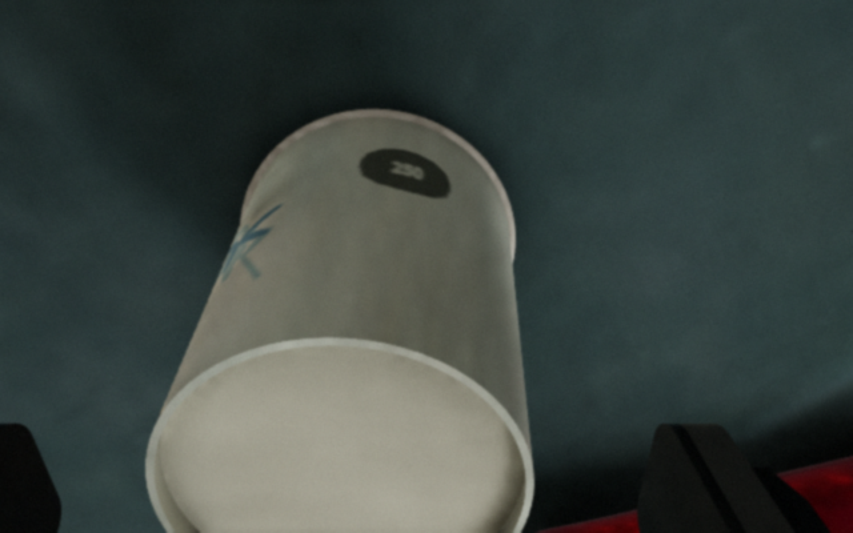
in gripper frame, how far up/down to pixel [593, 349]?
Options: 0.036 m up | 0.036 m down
0.036 m down
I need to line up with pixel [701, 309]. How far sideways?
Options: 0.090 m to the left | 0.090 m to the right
0.090 m to the right
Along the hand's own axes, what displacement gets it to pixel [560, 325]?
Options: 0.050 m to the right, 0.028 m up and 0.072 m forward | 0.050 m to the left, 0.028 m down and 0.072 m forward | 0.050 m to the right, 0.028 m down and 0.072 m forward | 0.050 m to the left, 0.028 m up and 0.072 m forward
0.050 m to the right, 0.028 m down and 0.072 m forward
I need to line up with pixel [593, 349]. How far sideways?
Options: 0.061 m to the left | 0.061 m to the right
0.061 m to the right
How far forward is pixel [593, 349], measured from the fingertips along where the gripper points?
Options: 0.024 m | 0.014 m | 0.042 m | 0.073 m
0.073 m
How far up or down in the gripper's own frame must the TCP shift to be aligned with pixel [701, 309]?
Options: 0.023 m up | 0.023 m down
0.023 m down
